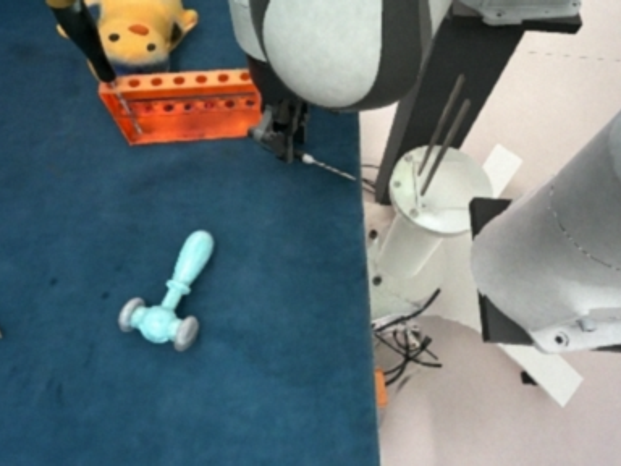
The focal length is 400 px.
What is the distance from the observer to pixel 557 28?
0.63 metres

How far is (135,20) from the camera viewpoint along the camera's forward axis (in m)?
0.52

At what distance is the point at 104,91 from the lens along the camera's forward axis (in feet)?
1.47

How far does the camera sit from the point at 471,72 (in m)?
0.74

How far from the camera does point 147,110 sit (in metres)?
0.52

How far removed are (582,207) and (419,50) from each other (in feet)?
0.62

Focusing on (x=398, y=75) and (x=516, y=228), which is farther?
(x=516, y=228)

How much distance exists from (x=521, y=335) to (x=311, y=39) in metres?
0.37

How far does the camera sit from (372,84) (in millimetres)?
204

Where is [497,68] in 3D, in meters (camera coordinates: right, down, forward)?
(0.341, -0.300, 0.726)

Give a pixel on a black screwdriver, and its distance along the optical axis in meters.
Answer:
(78,18), 0.368 meters

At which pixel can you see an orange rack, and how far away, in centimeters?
(178, 122), 54.1 centimeters

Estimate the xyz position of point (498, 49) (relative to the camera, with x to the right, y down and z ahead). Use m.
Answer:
(0.327, -0.318, 0.689)

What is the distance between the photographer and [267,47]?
21.2cm

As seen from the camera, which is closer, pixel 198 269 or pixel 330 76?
pixel 330 76

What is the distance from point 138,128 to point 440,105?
588 mm

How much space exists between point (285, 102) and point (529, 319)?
32.9 cm

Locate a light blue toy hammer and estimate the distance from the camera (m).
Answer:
(165, 326), 0.399 m

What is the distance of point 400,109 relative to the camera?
97.9 cm
